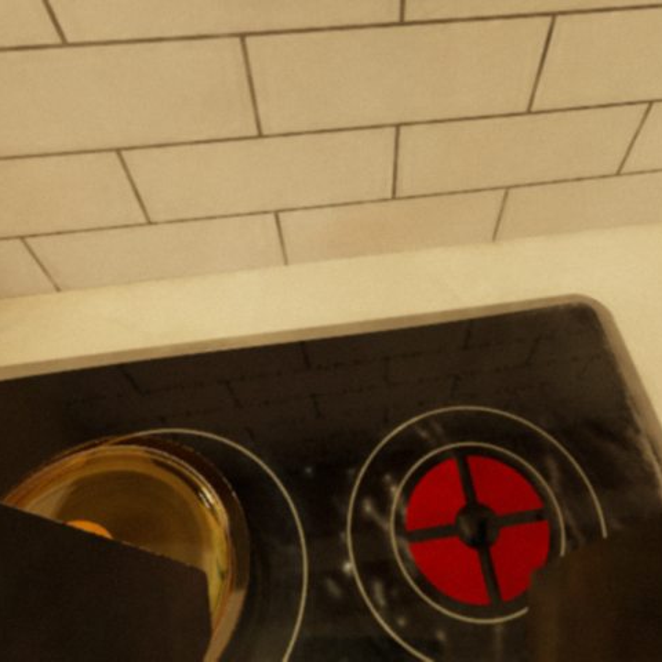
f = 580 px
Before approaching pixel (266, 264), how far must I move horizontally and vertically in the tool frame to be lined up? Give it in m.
Left 0.054 m, up 0.026 m
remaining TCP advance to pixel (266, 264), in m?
0.189 m
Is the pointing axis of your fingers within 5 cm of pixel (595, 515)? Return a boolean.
False
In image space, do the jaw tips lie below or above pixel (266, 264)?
Below
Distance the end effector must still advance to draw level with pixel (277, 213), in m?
0.168 m
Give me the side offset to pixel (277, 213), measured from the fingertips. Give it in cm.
Left 4.4 cm
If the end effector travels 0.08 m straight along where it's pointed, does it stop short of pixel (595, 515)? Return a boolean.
True
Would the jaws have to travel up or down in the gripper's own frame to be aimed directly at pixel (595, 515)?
Down
